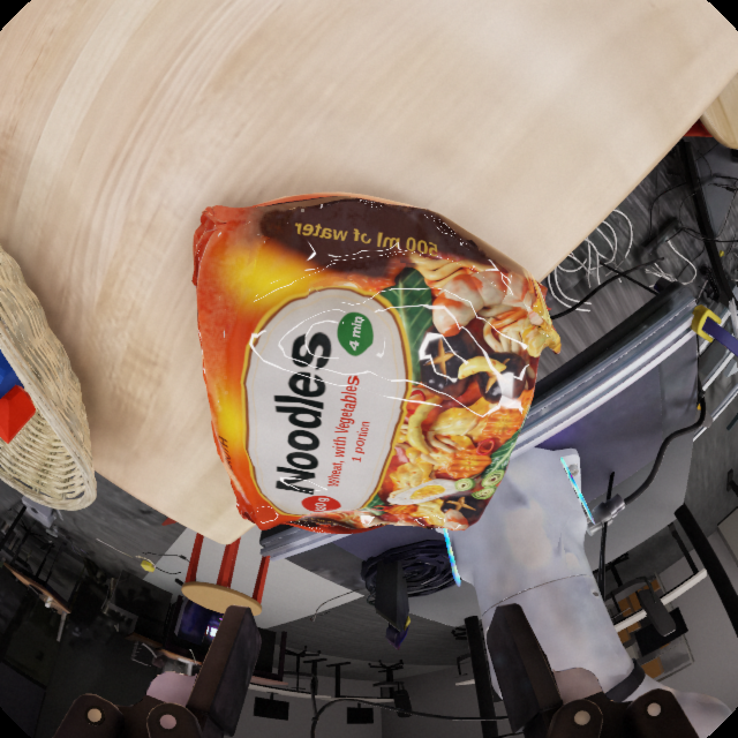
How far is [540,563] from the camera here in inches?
8.87

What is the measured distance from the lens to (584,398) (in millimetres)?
265

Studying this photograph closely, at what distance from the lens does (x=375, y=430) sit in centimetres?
12.1

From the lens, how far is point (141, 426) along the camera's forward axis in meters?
0.18

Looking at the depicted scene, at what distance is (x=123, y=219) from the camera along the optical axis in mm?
114

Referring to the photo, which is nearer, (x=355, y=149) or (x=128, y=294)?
(x=355, y=149)

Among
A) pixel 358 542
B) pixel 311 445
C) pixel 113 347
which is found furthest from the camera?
pixel 358 542

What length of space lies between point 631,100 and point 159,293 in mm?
229

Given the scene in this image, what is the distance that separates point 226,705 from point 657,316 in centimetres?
39.8

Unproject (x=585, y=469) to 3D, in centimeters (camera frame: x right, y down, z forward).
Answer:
(26.5, 12.3, 35.3)

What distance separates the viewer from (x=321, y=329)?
4.10 inches

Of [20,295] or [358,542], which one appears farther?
[358,542]

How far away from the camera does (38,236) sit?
0.11 meters

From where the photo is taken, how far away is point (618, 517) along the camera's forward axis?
1.456 ft

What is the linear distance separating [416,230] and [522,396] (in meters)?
0.07

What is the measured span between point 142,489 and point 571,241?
1.012 feet

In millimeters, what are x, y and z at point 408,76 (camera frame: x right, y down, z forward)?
(14, -104, 91)
